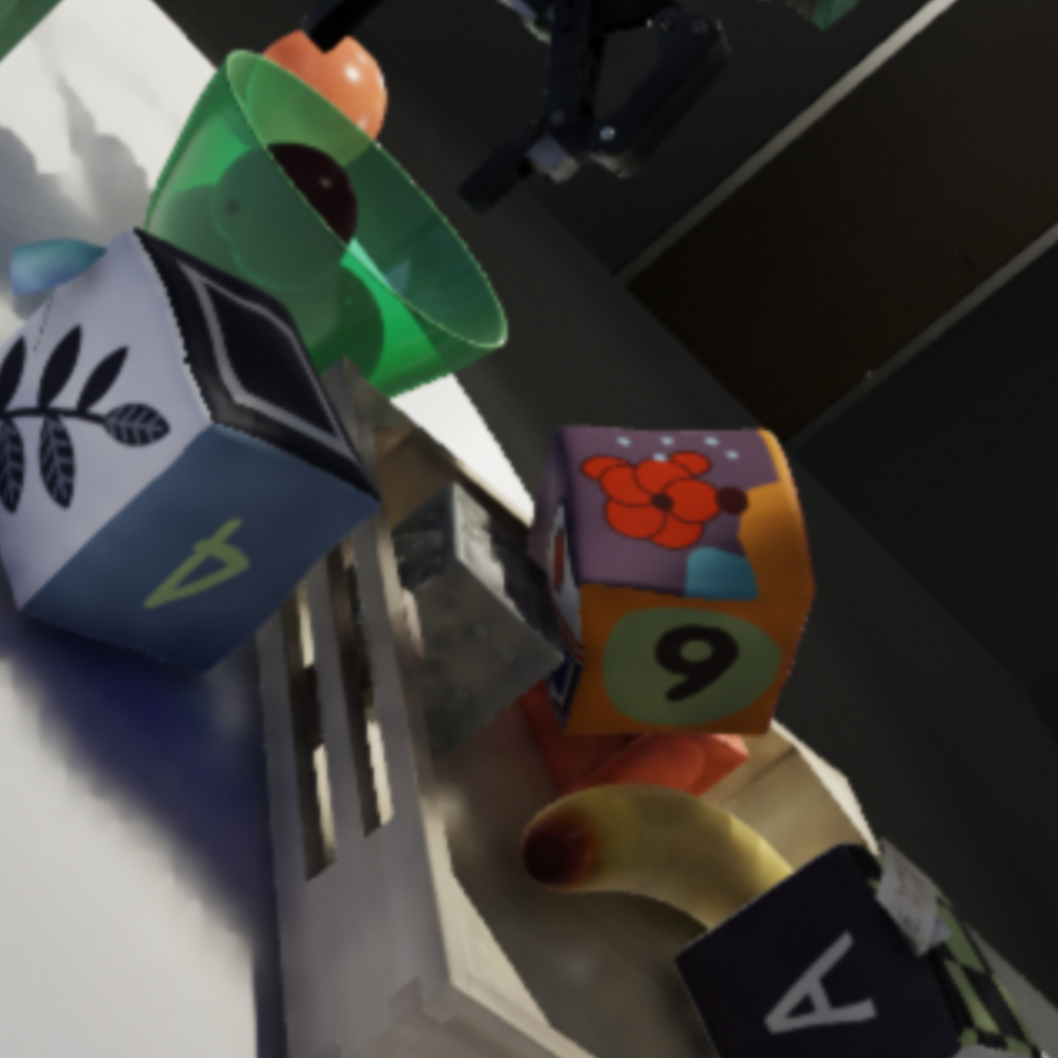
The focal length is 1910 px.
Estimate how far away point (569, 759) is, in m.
0.693
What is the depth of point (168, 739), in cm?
52.0
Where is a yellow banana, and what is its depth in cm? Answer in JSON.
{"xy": [599, 829], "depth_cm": 60.8}
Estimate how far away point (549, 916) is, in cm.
61.3
